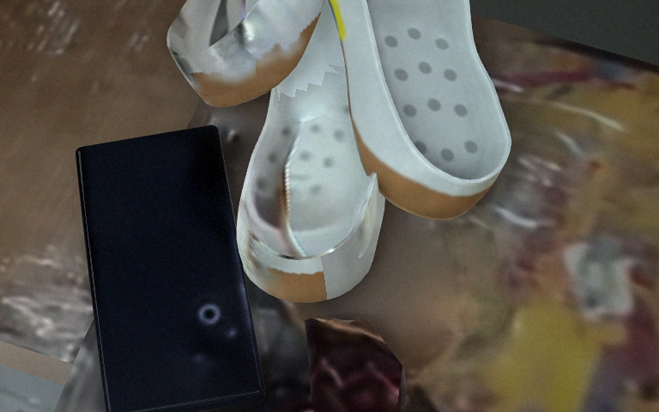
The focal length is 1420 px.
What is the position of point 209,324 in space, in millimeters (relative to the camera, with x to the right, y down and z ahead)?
(-62, 62, 737)

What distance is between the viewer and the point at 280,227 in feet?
2.448

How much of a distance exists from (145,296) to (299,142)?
11.9cm

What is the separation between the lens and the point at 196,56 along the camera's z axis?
771 millimetres

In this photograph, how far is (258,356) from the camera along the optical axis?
729 millimetres

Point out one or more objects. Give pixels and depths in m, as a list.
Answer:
- white sole [396, 89]: 0.759 m
- black phone [134, 191]: 0.780 m

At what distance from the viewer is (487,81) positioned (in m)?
0.776

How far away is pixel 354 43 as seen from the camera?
30.43 inches

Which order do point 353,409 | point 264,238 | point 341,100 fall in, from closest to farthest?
point 353,409
point 264,238
point 341,100

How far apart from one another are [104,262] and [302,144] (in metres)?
0.125

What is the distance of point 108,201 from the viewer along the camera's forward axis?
77.7cm

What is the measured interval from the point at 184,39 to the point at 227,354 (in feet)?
0.630

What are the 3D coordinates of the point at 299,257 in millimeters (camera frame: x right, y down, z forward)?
(-15, 26, 718)

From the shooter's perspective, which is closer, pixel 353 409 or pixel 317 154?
pixel 353 409

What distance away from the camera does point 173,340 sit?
0.733m

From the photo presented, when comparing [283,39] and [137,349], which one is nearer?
[137,349]

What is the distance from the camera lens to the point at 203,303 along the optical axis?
0.743 meters

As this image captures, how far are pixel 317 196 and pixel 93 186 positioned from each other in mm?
127
